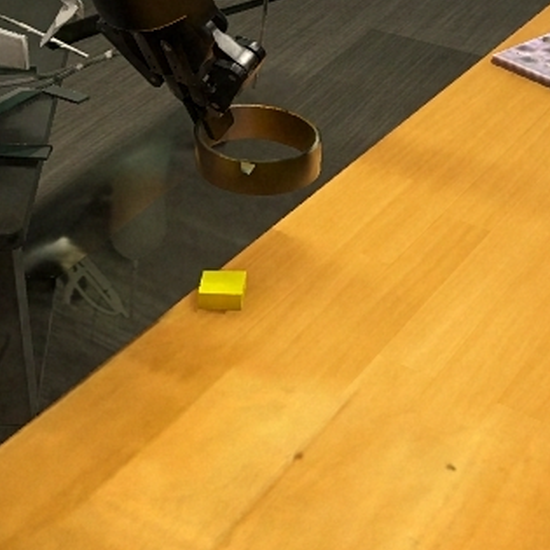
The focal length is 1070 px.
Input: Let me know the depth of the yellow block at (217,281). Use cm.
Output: Approx. 73.0 cm
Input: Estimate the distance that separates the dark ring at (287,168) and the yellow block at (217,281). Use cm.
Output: Approx. 9.5 cm
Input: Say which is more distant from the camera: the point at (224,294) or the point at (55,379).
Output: The point at (55,379)
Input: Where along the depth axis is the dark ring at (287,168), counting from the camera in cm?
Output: Approx. 69.3 cm
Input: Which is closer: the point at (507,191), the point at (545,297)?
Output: The point at (545,297)
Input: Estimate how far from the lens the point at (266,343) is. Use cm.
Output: Approx. 70.3 cm
